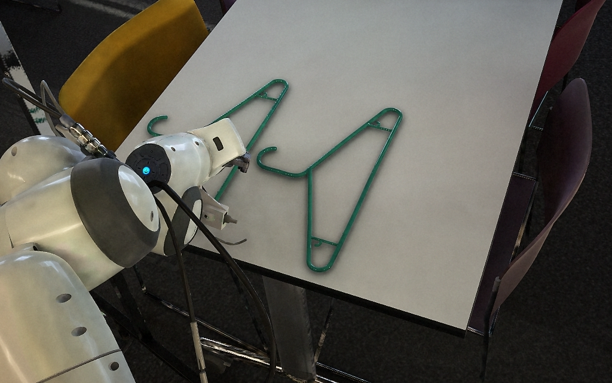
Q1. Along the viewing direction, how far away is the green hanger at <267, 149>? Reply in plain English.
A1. 4.4 ft or so.

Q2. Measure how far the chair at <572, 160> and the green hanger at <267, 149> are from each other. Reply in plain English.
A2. approx 2.0 ft

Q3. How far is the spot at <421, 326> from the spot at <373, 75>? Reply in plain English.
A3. I'd say 2.5 ft.

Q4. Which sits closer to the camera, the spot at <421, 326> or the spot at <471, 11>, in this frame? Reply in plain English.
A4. Pretty sure it's the spot at <471, 11>.

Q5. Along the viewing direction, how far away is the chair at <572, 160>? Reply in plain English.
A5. It's 4.4 ft away.

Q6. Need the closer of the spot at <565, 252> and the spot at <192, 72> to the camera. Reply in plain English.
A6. The spot at <192, 72> is closer to the camera.

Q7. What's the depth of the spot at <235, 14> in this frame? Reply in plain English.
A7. Around 5.4 ft.

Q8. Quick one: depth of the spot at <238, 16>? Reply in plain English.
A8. 5.4 ft.

